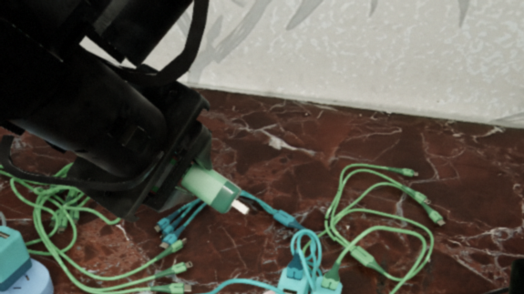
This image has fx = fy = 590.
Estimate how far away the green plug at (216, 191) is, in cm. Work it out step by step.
Actual size ≈ 2.7 cm
Edge pixels: (208, 204), (225, 178)
Apparent size = √((225 − 208)² + (204 − 178)²) = 31 px
Distance = focal length × actual size / apparent size = 590 × 2.7 / 31 = 51.4 cm
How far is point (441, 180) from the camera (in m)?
0.785
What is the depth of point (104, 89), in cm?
34.5
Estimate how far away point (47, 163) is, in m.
0.718
